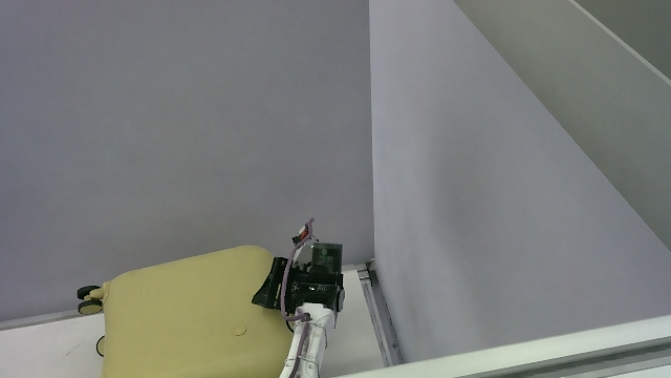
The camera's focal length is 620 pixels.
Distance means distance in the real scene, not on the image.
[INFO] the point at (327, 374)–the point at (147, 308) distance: 0.44 metres
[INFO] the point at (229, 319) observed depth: 1.28 metres
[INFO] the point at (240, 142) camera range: 1.40 metres
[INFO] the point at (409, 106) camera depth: 1.07 metres
